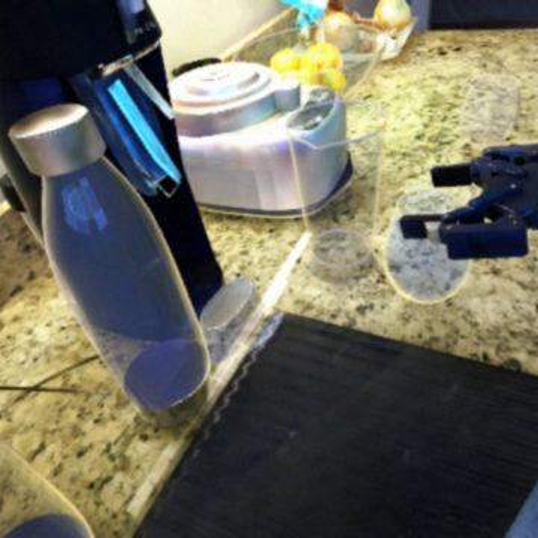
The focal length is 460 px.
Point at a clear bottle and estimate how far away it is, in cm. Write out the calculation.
Location: (120, 269)
Endpoints: (74, 315), (177, 270)
Size in the image = √((177 − 74)² + (315 − 270)²) = 112 px
True size ≈ 7.8 cm
Distance = focal length × true size / size in the image = 460 × 7.8 / 112 = 32.0 cm
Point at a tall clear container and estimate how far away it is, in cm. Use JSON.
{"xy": [332, 171], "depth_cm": 42.7}
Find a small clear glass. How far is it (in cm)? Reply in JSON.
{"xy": [496, 117], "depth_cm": 66.0}
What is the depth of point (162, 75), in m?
0.412
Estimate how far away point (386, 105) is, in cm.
87.4
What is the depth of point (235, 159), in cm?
56.8
